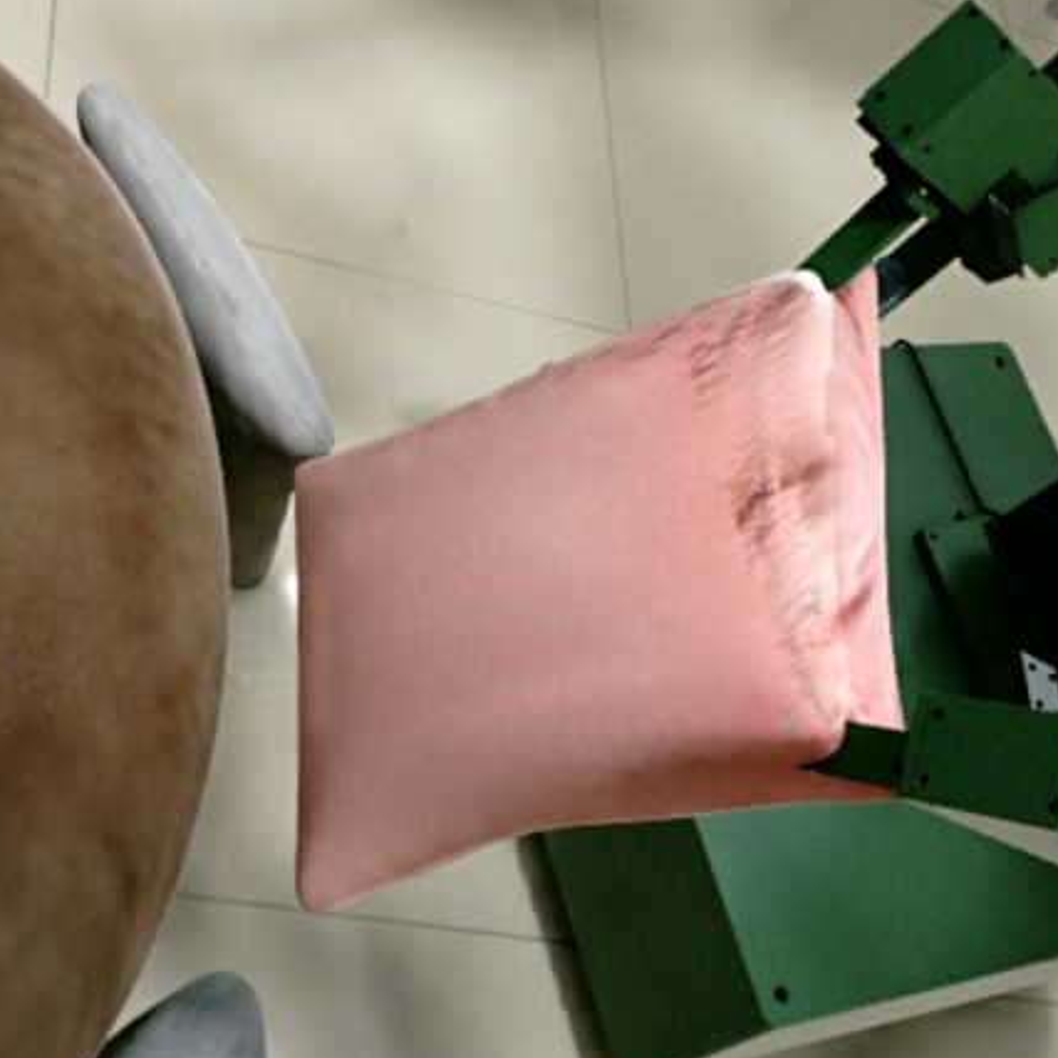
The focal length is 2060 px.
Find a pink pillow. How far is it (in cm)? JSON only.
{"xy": [538, 628], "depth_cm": 100.6}
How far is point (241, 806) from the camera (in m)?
1.577
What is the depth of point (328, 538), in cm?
117.1
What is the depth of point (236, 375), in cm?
133.3
